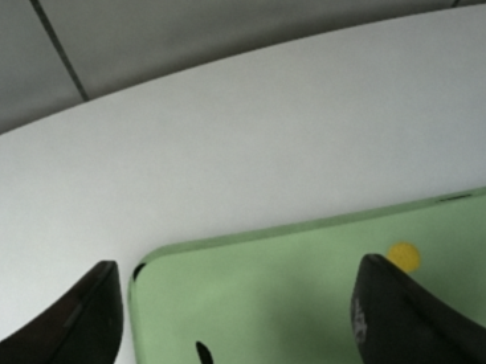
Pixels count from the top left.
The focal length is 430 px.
Input: Estimate the distance between the camera and the spot at pixel 278,176. Roughly is fine.
Output: 12 inches
Input: Which way to the spot at pixel 139,201 from the tool tip, left or right?
Output: left
Input: how far to the spot at pixel 294,229 from the fingertips
Roughly is fine.
Output: 7 inches
Input: State whether the spot at pixel 278,176 appears left or right of the gripper.
Output: right
Input: How far ahead of your fingertips is the spot at pixel 139,201, counting only the way the gripper faces? Roughly is fine.
Output: 7 inches
